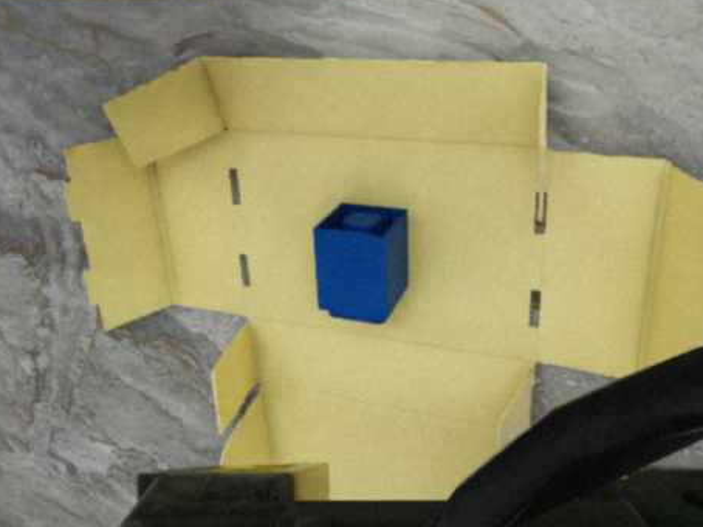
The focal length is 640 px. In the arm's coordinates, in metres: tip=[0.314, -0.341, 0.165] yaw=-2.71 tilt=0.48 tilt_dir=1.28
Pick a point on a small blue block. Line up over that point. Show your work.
Small blue block: pixel (360, 292)
Spot straight below the gripper: (497, 272)
Offset right in the image: about -0.052 m
Offset up in the image: about -0.003 m
Image right, in the arm's axes = (cos(yaw), sin(yaw)) = (cos(-2.71), sin(-2.71)) = (-0.908, -0.418)
Image up, in the arm's axes = (-sin(yaw), cos(yaw)) = (0.418, -0.908)
Move = offset right * image right + offset up * image up = -0.052 * (-0.908, -0.418) + (-0.003) * (0.418, -0.908) = (0.046, 0.024) m
Goal = tip + move = (0.314, -0.341) + (0.046, 0.024) = (0.360, -0.317) m
Distance to move = sqrt(0.046^2 + 0.024^2) = 0.052 m
Lined up already (within 0.02 m)? 0.052 >= 0.02, so no
